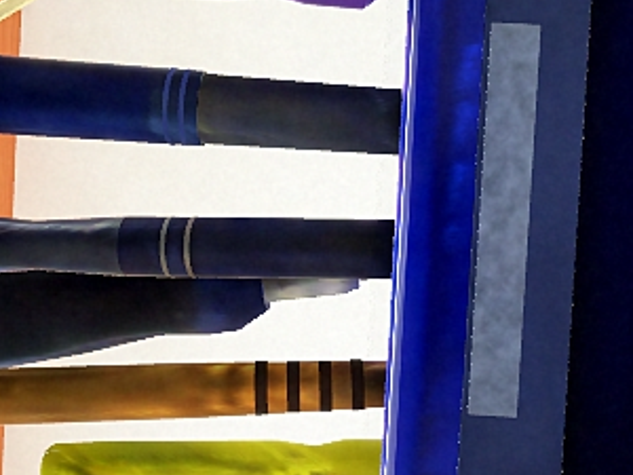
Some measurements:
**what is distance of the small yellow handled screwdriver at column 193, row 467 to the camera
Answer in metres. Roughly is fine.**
0.17 m.

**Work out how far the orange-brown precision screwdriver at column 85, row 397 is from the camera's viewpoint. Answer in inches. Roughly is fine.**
6 in.

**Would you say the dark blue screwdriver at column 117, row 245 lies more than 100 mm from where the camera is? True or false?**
True.

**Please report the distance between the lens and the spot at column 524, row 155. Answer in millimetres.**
133 mm.

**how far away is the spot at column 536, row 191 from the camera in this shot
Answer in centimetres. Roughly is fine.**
13 cm.

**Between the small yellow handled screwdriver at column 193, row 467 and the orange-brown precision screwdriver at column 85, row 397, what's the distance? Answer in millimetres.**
36 mm.

